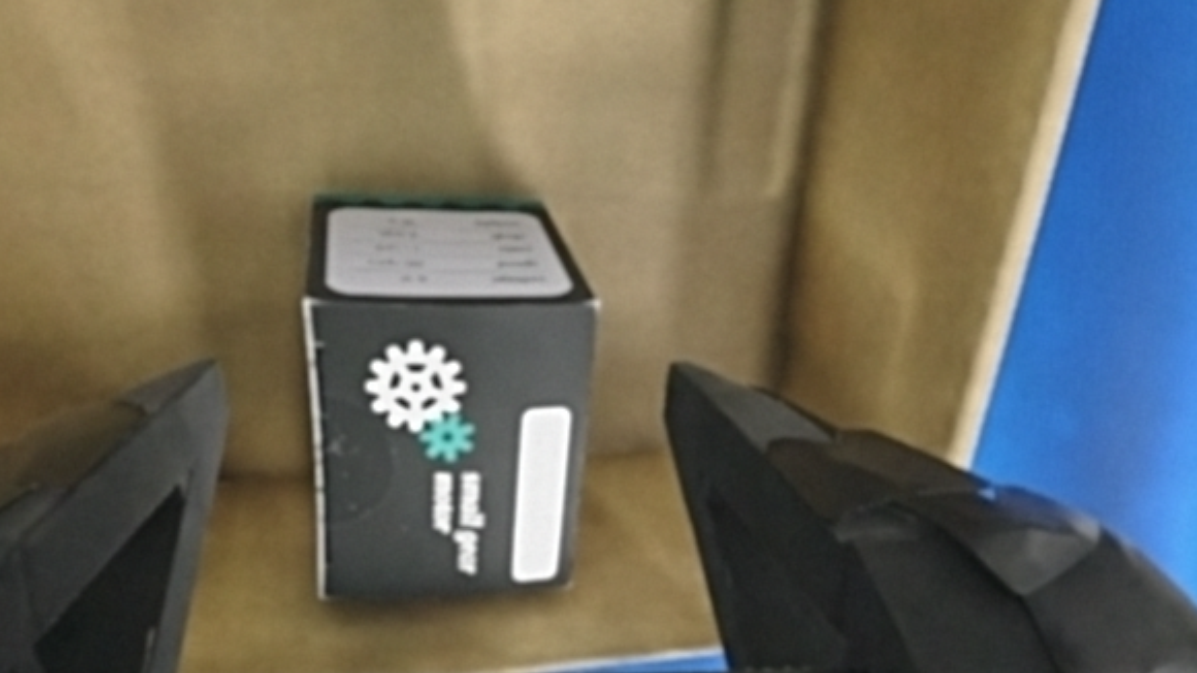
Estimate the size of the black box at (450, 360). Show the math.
Real span ≈ 7.6 cm
Endpoints: (450, 198), (450, 596)
Apparent span = 596 - 198 = 398 px
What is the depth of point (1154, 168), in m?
0.235
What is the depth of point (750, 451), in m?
0.122
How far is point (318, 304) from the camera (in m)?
0.154
